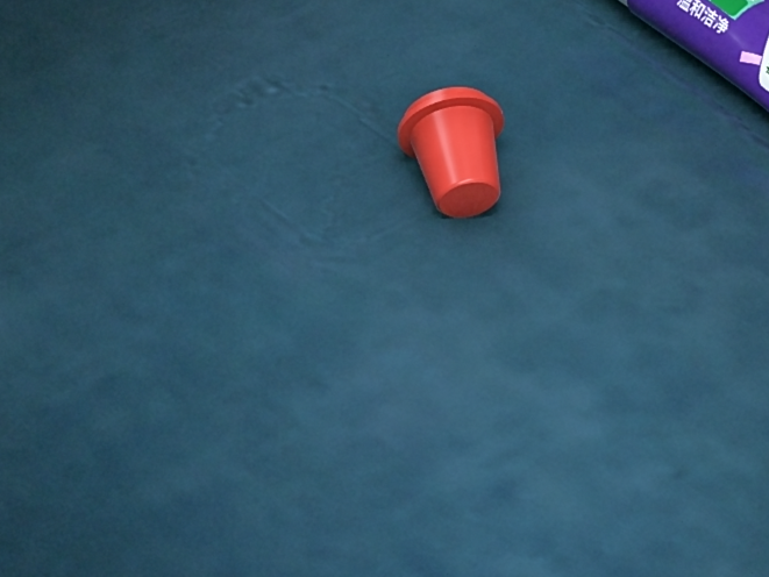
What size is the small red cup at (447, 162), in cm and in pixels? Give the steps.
Physical span: about 4.0 cm
Edges: (445, 215), (452, 87)
Span in the image = sqrt((452 - 445)^2 + (215 - 87)^2) = 128 px
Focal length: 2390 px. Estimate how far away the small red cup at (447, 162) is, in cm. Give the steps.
Distance = focal length * physical span / span in the image = 2390 * 4.0 / 128 = 74.7 cm
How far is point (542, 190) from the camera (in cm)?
75.5
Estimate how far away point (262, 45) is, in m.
0.797
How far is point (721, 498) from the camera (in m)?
0.662
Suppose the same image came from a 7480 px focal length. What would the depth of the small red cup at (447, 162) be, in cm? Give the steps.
Distance = focal length * physical span / span in the image = 7480 * 4.0 / 128 = 233.8 cm
